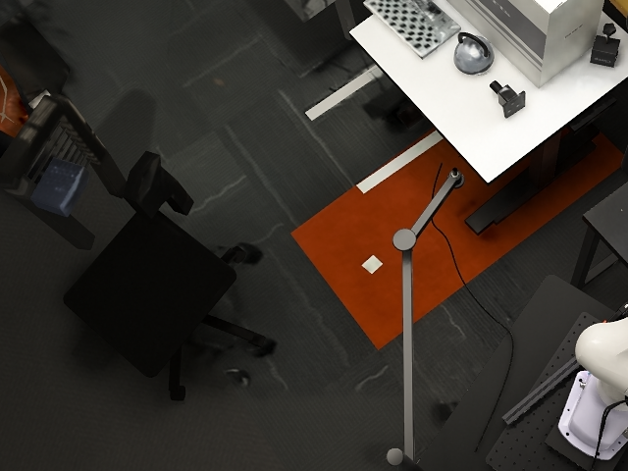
Seen from the camera, the grey kettle at (x=467, y=52) lies at a depth of 2.58 meters.
The offset in depth of the perforated grey panel at (x=408, y=23) relative to point (x=553, y=359) is 0.72 meters.
The z-distance from the camera to the black bracket at (x=517, y=102) is 2.51 meters.
Of the pair point (x=561, y=57) and point (x=244, y=243), the one farther out is point (x=244, y=243).
The camera's distance to point (x=454, y=313) comes out to 3.04 meters.
